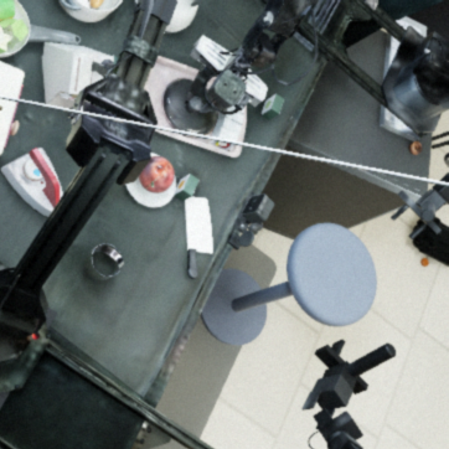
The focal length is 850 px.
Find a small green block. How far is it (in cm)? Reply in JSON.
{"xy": [182, 194], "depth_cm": 148.9}
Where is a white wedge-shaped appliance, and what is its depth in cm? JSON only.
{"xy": [40, 177], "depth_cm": 136.8}
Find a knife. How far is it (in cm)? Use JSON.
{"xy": [192, 206], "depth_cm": 151.9}
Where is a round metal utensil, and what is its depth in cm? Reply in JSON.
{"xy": [108, 249], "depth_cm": 135.8}
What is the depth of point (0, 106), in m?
1.286
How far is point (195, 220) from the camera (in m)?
1.513
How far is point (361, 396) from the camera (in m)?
2.530
